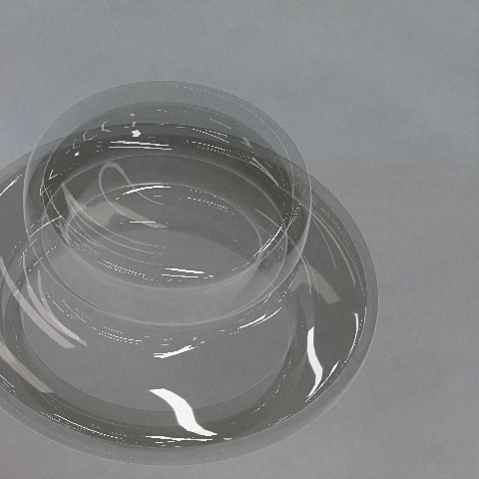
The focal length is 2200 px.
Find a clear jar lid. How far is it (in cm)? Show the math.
Location: (91, 334)
Endpoints: (18, 422), (304, 161)
Size in the image = √((304 − 18)² + (422 − 161)²) = 387 px
Real size ≈ 8.2 cm
Depth = focal length × real size ÷ size in the image = 2200 × 8.2 ÷ 387 = 46.6 cm
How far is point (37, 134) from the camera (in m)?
0.545
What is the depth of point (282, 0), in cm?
58.4
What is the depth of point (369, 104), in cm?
55.9
